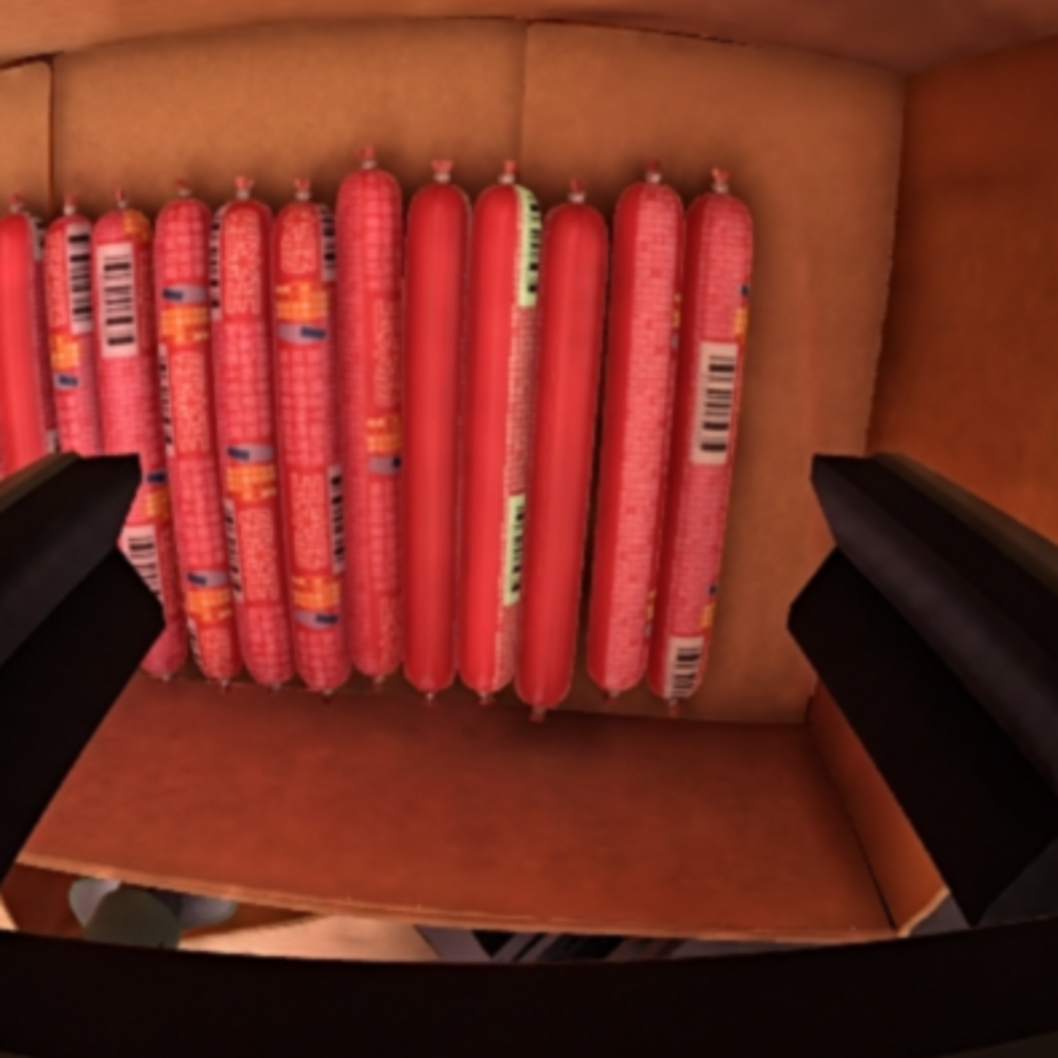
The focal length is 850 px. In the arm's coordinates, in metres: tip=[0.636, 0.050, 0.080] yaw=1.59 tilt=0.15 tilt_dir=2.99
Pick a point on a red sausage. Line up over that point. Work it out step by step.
Red sausage: pixel (587, 247)
Going straight down, the gripper lands at: (467, 422)
Error right in the image ≈ 0.028 m
Error up in the image ≈ 0.043 m
Image right, in the arm's axes = (cos(yaw), sin(yaw)) = (cos(1.59), sin(1.59)) = (-0.019, 1.000)
Image up, in the arm's axes = (-sin(yaw), cos(yaw)) = (-1.000, -0.019)
Move = error right × image right + error up × image up = 0.028 × (-0.019, 1.000) + 0.043 × (-1.000, -0.019) = (-0.044, 0.027) m
Target = tip + move = (0.636, 0.050) + (-0.044, 0.027) = (0.592, 0.077) m
Distance to move = √((-0.044)² + 0.027²) = 0.052 m
Already lined up (within 0.02 m)? 0.052 ≥ 0.02, so no
